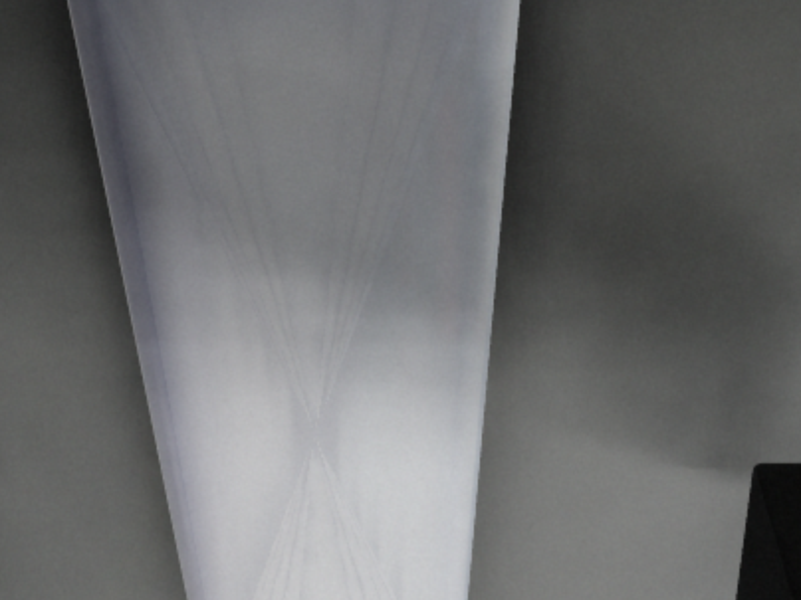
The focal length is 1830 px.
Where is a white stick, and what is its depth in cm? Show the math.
Location: (340, 258)
Edge pixels: (115, 240), (499, 240)
Apparent size = 499 - 115 = 384 px
Physical size: about 2.0 cm
Distance from the camera = focal length * physical size / apparent size = 1830 * 2.0 / 384 = 9.5 cm
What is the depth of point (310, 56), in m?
0.08
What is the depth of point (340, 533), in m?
0.12
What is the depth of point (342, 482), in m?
0.11
